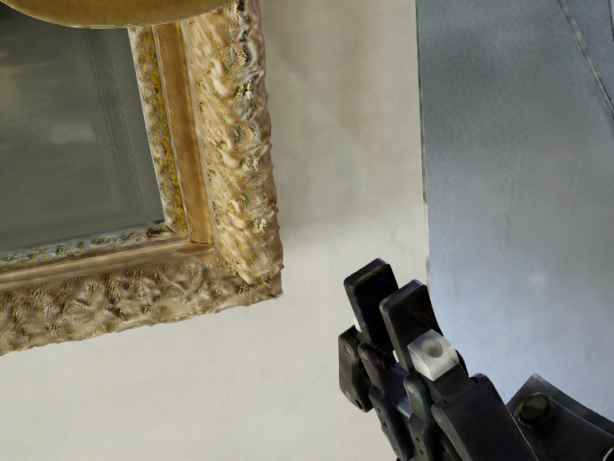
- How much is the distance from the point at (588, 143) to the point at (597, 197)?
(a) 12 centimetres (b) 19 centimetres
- (a)
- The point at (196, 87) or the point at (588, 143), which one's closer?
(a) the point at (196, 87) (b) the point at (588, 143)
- (a)
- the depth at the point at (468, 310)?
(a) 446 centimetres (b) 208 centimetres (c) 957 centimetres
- (b)
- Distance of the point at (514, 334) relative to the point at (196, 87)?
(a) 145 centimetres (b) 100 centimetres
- (a)
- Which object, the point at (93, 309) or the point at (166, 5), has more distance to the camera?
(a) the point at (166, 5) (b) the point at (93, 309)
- (b)
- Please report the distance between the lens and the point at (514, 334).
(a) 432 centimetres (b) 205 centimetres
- (b)
